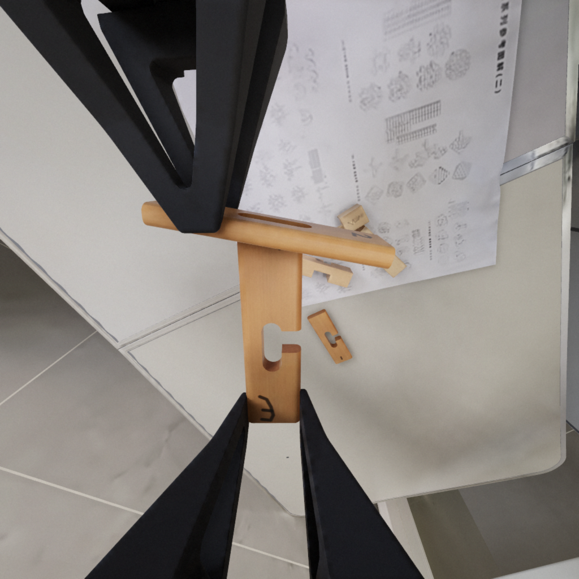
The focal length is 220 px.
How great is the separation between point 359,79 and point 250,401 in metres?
0.27

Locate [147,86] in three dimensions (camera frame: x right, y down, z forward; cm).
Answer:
(-5.6, -7.9, 8.8)

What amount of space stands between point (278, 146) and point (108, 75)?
19.3 centimetres

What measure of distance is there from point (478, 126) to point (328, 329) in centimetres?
26.3

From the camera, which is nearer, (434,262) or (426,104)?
(426,104)

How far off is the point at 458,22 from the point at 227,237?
0.27 m

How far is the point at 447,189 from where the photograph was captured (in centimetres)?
23.4

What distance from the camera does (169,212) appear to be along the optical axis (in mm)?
75

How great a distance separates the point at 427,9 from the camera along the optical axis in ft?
0.58

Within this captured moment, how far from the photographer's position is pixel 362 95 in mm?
204

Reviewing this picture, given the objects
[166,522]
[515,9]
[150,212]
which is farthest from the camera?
[515,9]

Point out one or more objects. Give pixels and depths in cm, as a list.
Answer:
- slotted wooden bar [341, 247]: 8.1 cm
- slotted wood stick [336, 350]: 32.9 cm
- notched wood stick [276, 275]: 9.6 cm

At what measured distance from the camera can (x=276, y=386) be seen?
11.0 cm

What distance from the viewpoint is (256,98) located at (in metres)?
0.09

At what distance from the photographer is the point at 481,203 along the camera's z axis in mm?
239

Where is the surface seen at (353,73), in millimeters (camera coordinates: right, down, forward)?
(57, -191, 198)

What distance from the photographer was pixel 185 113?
0.22 metres

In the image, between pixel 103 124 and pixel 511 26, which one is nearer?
pixel 103 124
